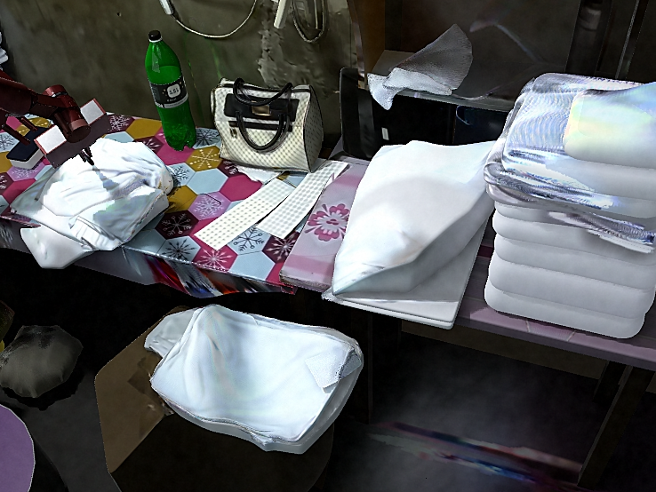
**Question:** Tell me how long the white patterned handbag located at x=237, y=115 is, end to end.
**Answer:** approximately 29 cm

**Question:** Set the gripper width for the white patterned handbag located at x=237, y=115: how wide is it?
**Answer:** approximately 20 cm

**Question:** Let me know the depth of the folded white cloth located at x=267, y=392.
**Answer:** approximately 162 cm

